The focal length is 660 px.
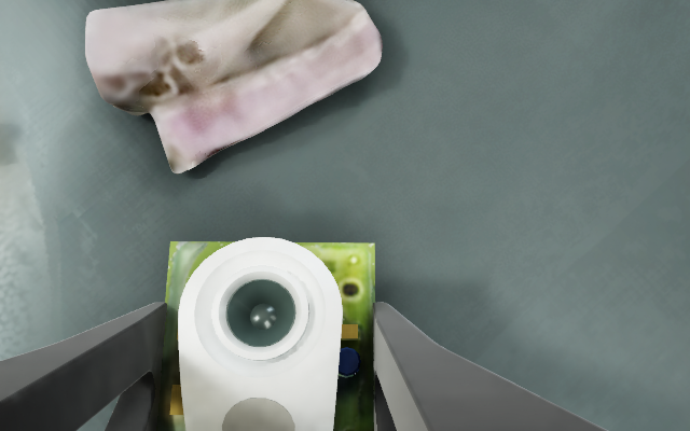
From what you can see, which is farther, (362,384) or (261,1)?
(261,1)

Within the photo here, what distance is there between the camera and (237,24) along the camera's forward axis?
15.7cm

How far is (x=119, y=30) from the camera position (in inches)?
5.92

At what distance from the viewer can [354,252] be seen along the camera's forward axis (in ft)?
0.420

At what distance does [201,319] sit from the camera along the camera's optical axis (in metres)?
0.108

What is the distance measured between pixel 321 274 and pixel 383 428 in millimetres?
28

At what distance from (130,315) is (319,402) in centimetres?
3.6

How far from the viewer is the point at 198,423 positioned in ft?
0.352

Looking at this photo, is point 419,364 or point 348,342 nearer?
point 419,364

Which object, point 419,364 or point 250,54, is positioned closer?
point 419,364

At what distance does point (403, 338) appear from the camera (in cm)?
9.6

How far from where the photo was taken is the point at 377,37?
16.1 centimetres

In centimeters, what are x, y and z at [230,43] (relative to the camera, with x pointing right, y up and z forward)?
(-2.8, 4.1, 15.8)

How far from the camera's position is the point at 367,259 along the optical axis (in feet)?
0.419

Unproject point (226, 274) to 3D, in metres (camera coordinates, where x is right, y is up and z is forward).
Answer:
(-0.020, -0.010, 0.111)

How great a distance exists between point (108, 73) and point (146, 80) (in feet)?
0.033
